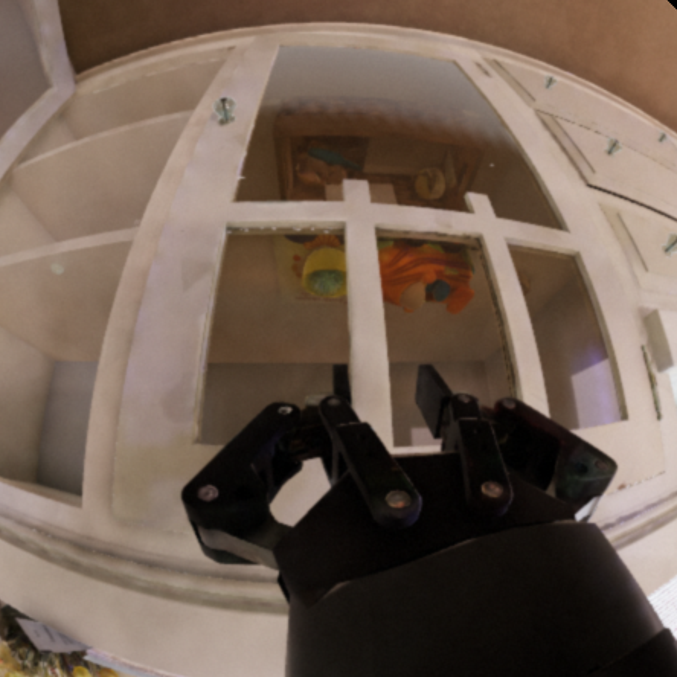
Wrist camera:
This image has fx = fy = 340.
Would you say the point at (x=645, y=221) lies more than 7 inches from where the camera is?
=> Yes
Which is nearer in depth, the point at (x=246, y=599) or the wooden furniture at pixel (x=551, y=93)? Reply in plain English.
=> Of the point at (x=246, y=599) and the wooden furniture at pixel (x=551, y=93), the one in front from the camera's view is the point at (x=246, y=599).
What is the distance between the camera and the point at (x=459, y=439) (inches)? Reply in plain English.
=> Measured from the camera, the point at (x=459, y=439) is 3.9 inches away.
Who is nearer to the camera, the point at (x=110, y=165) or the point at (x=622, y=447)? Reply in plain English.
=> Of the point at (x=110, y=165) and the point at (x=622, y=447), nearest the camera position is the point at (x=622, y=447).
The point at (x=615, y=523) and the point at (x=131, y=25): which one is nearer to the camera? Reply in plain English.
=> Of the point at (x=615, y=523) and the point at (x=131, y=25), the one in front from the camera's view is the point at (x=615, y=523).
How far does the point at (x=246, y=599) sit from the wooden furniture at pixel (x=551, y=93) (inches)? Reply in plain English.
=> The actual distance between the wooden furniture at pixel (x=551, y=93) and the point at (x=246, y=599) is close to 35.9 inches.
